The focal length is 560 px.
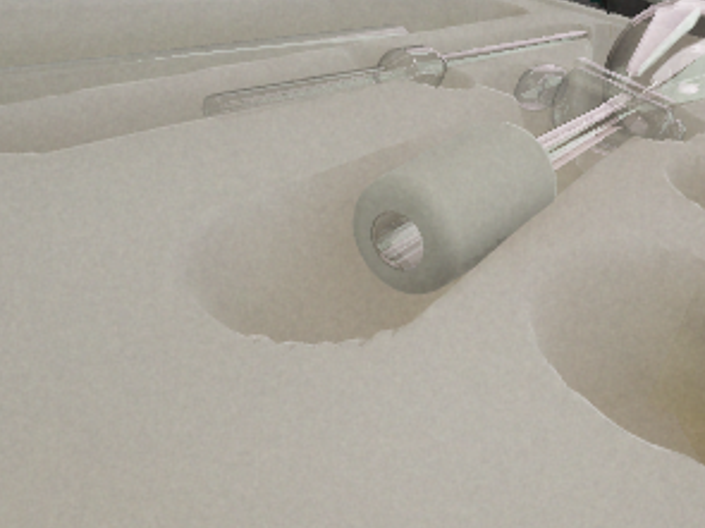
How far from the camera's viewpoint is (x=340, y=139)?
0.298 ft

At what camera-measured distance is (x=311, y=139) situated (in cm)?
9.0

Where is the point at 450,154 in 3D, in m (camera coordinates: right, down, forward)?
(0.013, -0.014, 0.070)

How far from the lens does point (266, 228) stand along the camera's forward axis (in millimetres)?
74

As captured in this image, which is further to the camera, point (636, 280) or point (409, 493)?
point (636, 280)

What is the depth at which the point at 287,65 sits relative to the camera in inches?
4.79

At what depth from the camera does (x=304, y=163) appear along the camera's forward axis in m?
0.083

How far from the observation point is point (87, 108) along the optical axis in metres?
0.096

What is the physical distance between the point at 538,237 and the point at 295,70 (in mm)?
73

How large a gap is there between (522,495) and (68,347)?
37 mm

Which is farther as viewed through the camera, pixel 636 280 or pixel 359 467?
pixel 636 280

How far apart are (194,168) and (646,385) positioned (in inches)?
2.66

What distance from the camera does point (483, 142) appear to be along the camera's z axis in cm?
7.4

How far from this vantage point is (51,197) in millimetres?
71

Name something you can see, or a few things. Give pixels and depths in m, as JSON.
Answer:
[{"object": "long glass tube", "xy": [321, 87], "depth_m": 0.106}]

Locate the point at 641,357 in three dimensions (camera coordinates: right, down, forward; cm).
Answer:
(4.1, 1.3, 7.3)
